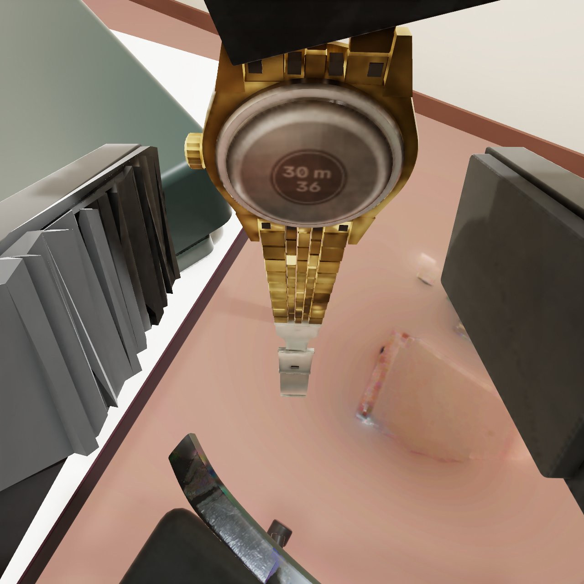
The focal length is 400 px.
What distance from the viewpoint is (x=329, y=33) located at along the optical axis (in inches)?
1.51

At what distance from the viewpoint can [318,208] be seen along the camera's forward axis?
7.1cm

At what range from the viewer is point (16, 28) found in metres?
0.423

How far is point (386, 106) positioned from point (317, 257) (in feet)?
0.131

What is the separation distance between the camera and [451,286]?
0.079 m

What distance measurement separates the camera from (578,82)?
1.253 meters

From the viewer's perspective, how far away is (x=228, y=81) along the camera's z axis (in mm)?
54

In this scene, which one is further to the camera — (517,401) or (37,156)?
(37,156)

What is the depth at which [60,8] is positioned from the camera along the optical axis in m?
0.438

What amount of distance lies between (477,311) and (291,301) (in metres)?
0.055

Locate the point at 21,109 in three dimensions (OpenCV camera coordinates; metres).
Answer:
(-0.247, -0.167, 0.367)

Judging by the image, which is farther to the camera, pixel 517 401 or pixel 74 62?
pixel 74 62

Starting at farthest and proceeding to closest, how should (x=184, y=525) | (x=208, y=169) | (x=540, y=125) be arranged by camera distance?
(x=540, y=125), (x=184, y=525), (x=208, y=169)

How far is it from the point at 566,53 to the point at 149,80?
137.6cm

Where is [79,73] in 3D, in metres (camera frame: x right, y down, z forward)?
(-0.206, -0.212, 0.388)

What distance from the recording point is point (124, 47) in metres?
0.408

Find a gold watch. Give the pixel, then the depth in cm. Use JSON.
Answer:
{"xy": [326, 104], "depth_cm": 5.4}

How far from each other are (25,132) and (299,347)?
1.153 feet
